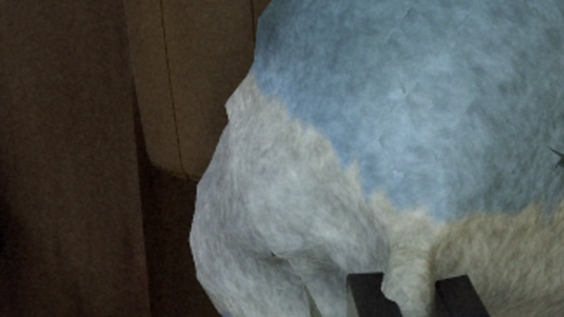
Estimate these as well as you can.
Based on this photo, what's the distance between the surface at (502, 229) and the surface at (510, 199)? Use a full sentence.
The direct distance between the surface at (502, 229) and the surface at (510, 199) works out to 0.2 inches.
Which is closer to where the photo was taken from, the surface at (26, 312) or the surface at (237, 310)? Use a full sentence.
For the surface at (26, 312) versus the surface at (237, 310), closer to the camera is the surface at (237, 310).
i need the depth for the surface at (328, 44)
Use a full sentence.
From where the picture was taken, the surface at (328, 44) is about 7.2 inches away.
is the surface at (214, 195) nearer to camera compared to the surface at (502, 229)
Nope
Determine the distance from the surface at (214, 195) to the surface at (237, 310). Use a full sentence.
The surface at (237, 310) lies at a distance from the surface at (214, 195) of about 1.1 inches.
